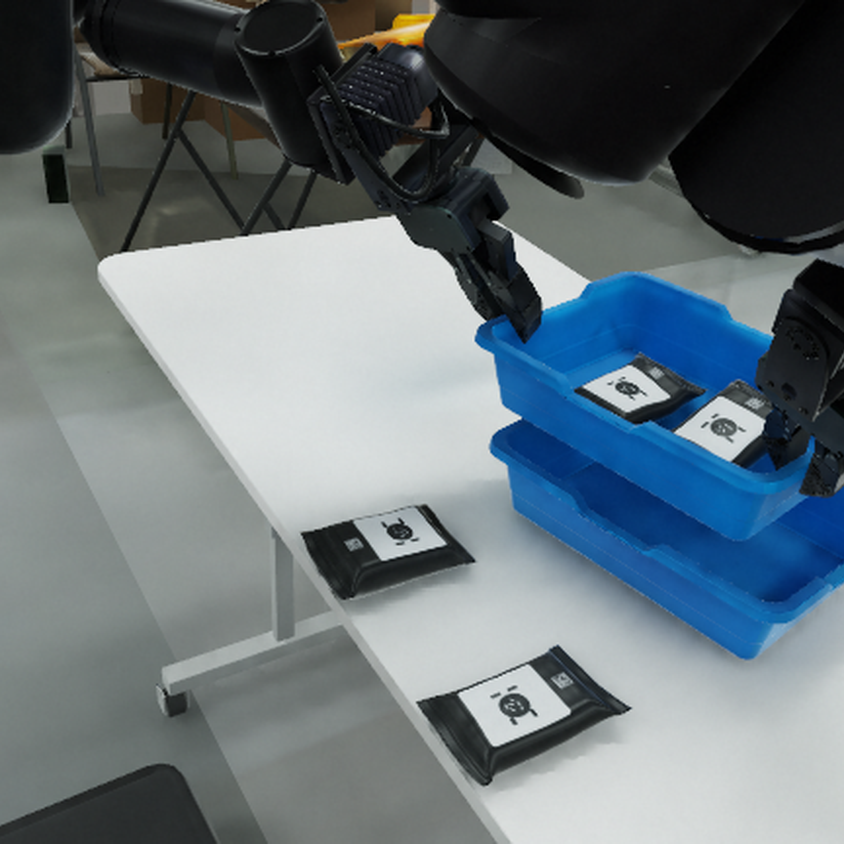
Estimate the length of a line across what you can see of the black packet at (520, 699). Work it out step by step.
True size ≈ 6.8 cm
Endpoints: (505, 670), (547, 750)
Size in pixels = √((547 − 505)² + (750 − 670)²) = 90 px
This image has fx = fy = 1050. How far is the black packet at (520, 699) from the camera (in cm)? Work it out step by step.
Distance = focal length × true size ÷ size in pixels = 1050 × 6.8 ÷ 90 = 79.3 cm
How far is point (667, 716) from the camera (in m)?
0.79
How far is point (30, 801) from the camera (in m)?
1.54
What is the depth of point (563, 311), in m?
1.01
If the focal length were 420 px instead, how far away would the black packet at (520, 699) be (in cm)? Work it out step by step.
Distance = focal length × true size ÷ size in pixels = 420 × 6.8 ÷ 90 = 31.7 cm
